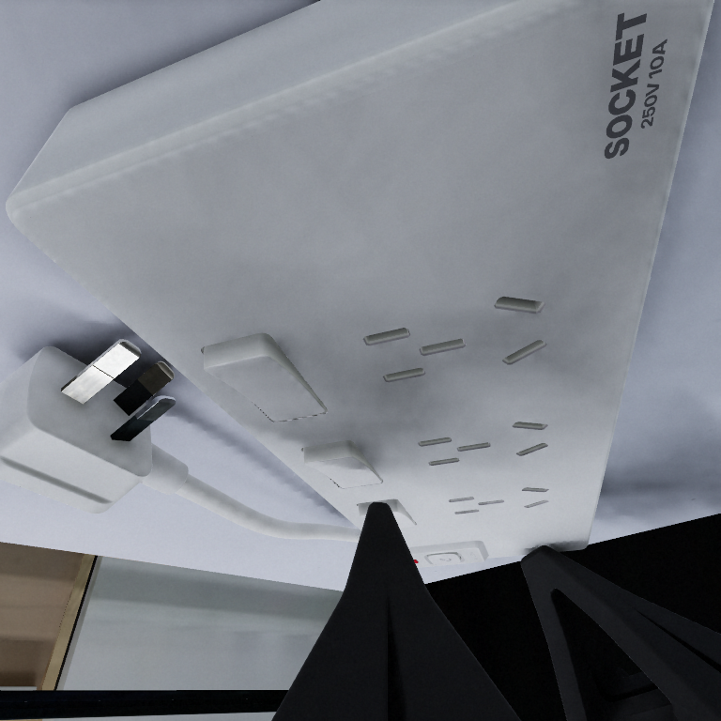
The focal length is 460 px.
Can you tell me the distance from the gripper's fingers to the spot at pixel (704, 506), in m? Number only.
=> 0.206
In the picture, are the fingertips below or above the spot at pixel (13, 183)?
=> below
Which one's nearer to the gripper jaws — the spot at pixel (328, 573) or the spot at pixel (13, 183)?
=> spot at pixel (13, 183)
